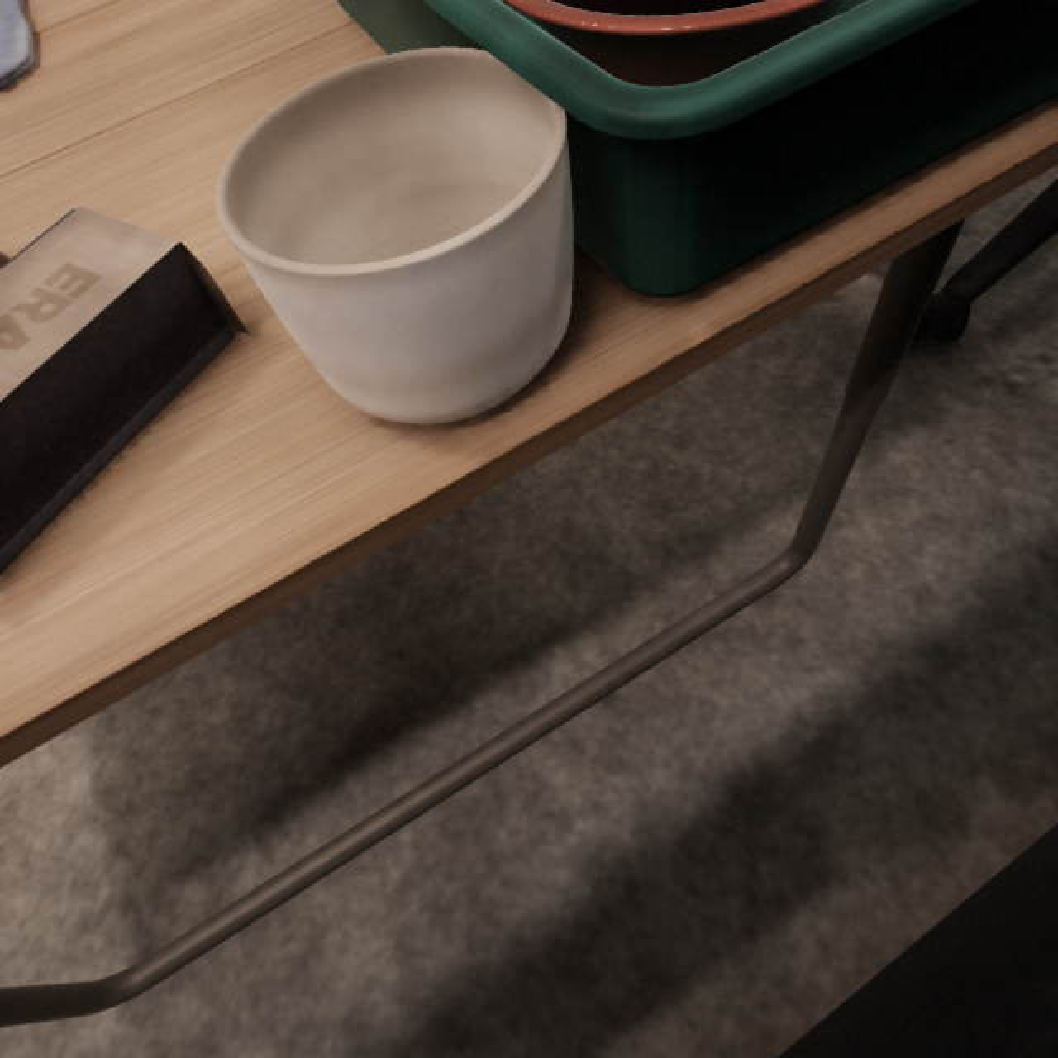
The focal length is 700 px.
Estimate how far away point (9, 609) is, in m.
0.212
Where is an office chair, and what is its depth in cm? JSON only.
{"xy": [1022, 240], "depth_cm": 66.9}
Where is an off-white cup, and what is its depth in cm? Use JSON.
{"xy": [467, 252], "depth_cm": 16.5}
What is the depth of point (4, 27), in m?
0.415
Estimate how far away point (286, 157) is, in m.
0.213
